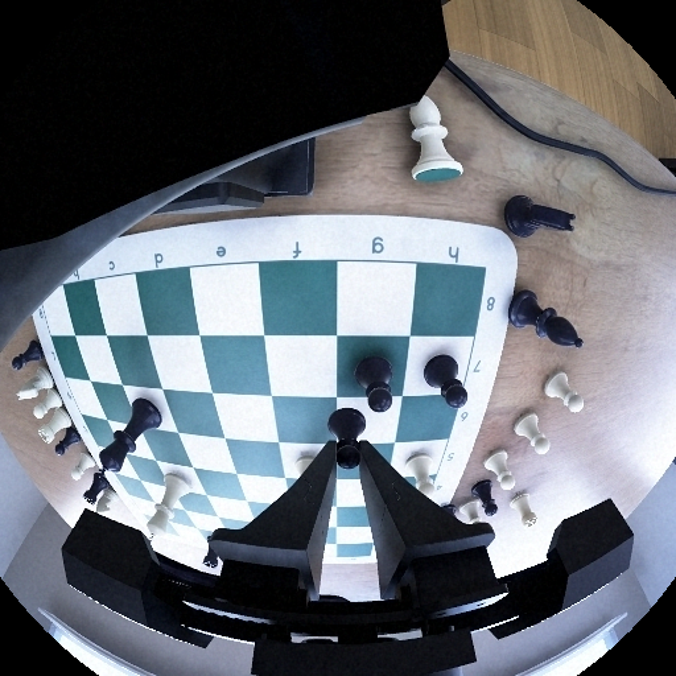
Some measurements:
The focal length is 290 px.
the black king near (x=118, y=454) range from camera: 12.3 cm
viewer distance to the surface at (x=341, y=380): 15.8 cm
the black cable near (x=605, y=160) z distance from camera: 9.6 cm
